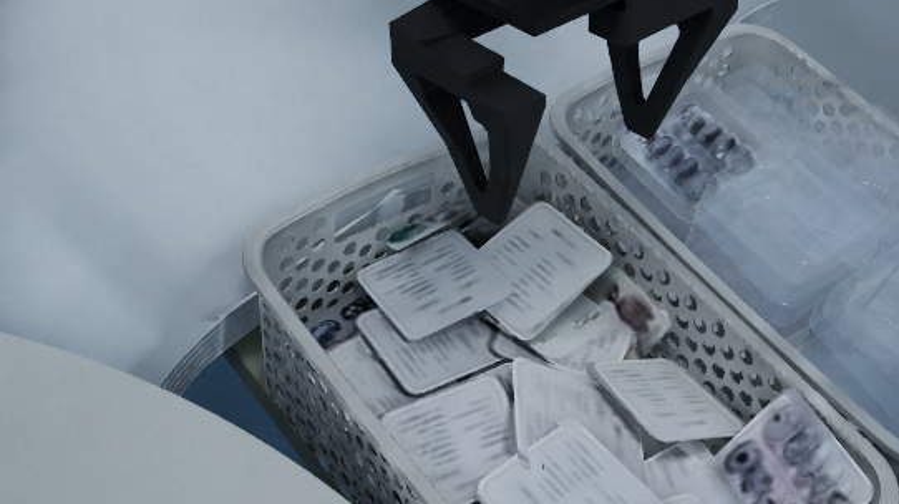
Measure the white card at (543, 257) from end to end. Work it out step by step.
Physical size ≈ 6.8 cm
Edges: (489, 312), (576, 225)
Apparent size = √((576 − 489)² + (312 − 225)²) = 123 px
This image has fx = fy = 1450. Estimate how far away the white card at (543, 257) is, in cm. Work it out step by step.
Depth = focal length × physical size / apparent size = 1450 × 6.8 / 123 = 80.2 cm
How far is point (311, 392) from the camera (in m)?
0.70
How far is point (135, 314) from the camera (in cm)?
72.7
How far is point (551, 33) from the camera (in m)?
0.96
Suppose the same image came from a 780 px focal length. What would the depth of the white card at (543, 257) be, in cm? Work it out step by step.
Depth = focal length × physical size / apparent size = 780 × 6.8 / 123 = 43.1 cm
